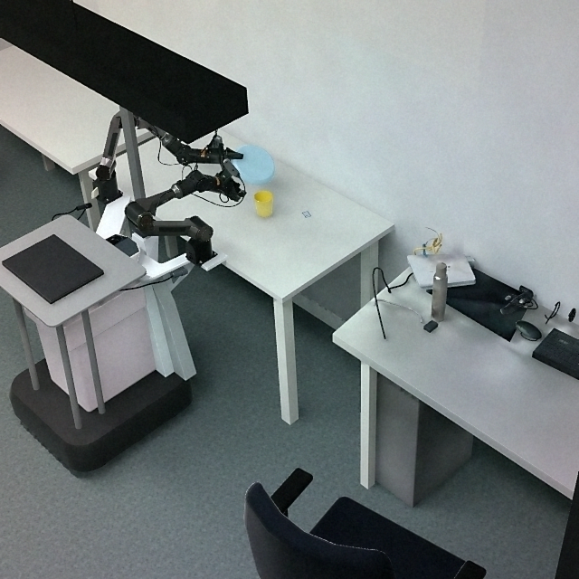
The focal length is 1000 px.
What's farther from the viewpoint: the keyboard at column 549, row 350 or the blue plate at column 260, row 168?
blue plate

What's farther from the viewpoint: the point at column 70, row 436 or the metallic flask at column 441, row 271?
point at column 70, row 436

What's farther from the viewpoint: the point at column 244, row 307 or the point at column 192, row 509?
point at column 244, row 307

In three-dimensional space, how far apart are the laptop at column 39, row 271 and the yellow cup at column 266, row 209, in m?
0.90

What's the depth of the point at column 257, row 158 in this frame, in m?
3.90

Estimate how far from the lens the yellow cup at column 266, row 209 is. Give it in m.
3.89

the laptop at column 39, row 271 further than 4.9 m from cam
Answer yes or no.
no

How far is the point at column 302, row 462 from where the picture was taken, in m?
3.94

